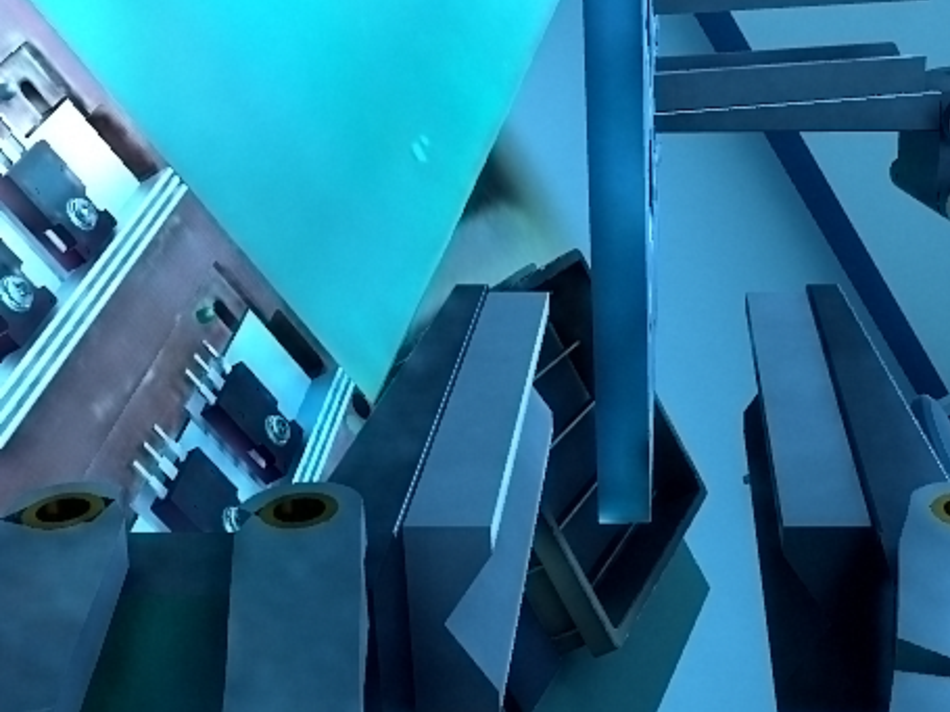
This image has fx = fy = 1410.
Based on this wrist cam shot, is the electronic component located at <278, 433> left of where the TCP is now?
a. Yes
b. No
a
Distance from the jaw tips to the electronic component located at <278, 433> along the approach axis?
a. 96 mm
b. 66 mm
a
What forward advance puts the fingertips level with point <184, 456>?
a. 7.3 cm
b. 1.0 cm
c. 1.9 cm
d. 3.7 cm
a
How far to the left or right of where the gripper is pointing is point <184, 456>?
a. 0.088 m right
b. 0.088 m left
b
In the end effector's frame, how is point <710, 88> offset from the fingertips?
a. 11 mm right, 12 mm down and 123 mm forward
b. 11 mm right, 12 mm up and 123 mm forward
b
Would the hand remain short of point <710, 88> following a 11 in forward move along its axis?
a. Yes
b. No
b
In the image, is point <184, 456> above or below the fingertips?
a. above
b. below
b
